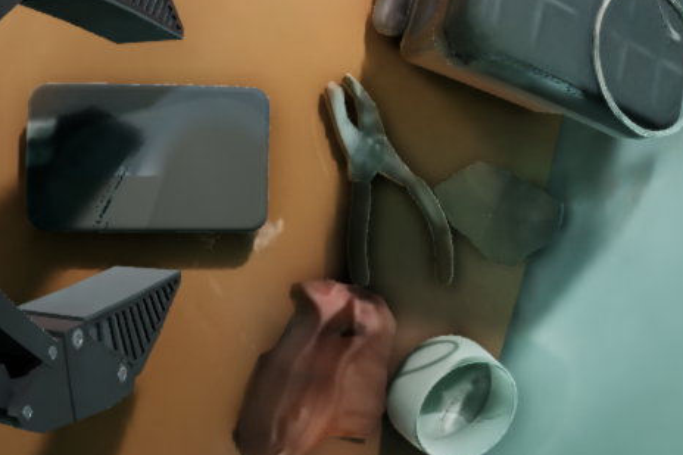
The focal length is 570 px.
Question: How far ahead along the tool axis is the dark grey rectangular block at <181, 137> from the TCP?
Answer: 0.020 m

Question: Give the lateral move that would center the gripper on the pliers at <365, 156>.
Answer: 0.074 m right

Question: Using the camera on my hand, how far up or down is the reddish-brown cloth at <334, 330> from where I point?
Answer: 0.081 m down

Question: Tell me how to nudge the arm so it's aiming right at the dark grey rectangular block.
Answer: 0.001 m right, then 0.007 m up

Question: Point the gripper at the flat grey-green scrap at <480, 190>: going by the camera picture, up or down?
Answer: down

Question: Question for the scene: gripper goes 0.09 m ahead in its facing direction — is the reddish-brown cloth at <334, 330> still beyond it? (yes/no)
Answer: no

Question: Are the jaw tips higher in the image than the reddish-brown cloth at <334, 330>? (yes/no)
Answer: yes

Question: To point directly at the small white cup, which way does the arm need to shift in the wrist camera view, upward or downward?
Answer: down

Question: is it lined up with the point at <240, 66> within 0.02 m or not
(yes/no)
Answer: no

